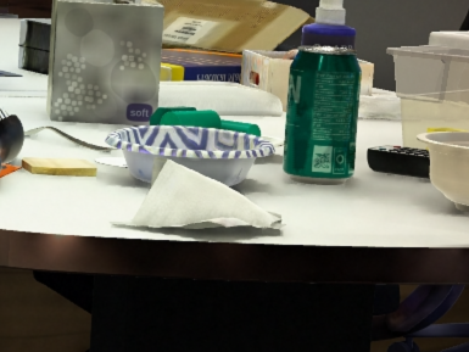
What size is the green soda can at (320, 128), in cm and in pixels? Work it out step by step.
True size ≈ 12.6 cm
Endpoints: (316, 184), (327, 46)
Apparent size = sqrt((327 - 316)^2 + (184 - 46)^2) = 138 px
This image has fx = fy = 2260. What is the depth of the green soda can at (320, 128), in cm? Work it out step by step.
Distance = focal length * true size / apparent size = 2260 * 12.6 / 138 = 206.3 cm
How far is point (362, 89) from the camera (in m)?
2.723
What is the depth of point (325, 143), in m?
2.041
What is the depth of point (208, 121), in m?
2.232
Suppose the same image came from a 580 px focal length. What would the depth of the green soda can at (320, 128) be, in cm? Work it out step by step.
Distance = focal length * true size / apparent size = 580 * 12.6 / 138 = 53.0 cm
